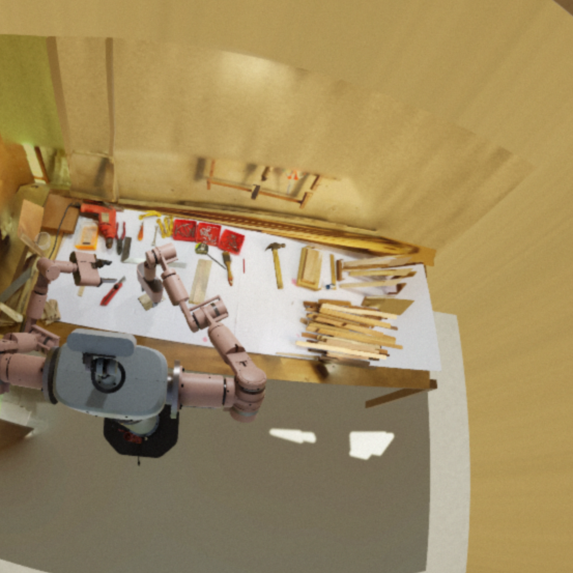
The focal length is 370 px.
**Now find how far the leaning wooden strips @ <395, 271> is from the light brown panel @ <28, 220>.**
Approximately 1.82 meters.

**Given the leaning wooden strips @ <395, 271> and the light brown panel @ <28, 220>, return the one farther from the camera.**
The leaning wooden strips.

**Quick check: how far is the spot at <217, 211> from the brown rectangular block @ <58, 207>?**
Approximately 0.81 meters.

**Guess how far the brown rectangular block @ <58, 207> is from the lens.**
Approximately 1.55 meters.

